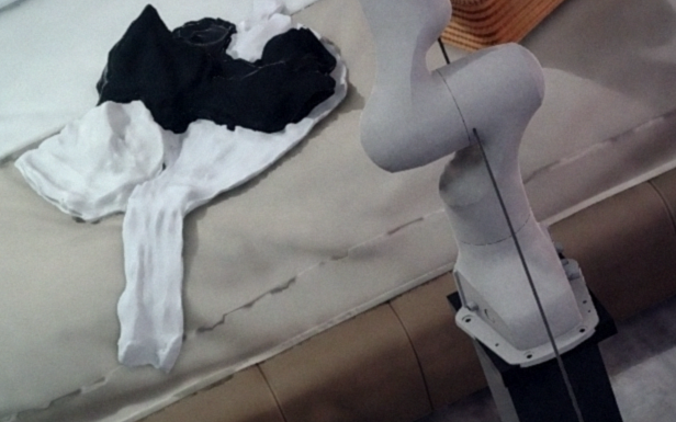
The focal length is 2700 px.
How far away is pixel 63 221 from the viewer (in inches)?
166.17

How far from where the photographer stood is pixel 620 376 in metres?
4.26

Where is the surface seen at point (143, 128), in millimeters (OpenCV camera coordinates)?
(-306, -129, 4244)

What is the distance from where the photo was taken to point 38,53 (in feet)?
15.05

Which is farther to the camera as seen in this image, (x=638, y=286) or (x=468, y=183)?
(x=638, y=286)

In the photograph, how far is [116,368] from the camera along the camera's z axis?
4116mm

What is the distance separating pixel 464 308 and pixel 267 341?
1.700 ft

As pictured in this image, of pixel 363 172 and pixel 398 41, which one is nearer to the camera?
pixel 398 41

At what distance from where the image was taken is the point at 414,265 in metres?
4.19

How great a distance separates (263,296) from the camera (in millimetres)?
4132

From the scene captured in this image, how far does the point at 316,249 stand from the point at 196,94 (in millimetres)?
329

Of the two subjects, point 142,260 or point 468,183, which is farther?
point 142,260

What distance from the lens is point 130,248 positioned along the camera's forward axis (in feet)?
13.49

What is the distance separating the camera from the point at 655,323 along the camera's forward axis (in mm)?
4331

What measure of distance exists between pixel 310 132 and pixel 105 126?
0.32m

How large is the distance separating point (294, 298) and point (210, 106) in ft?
1.11

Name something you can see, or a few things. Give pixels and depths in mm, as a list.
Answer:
- black clothes (181,73): 4259 mm
- white bunched cloth (115,157): 4215 mm
- white shirt (149,254): 4110 mm

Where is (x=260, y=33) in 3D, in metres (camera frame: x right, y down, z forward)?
(-0.125, -0.286, 4.346)
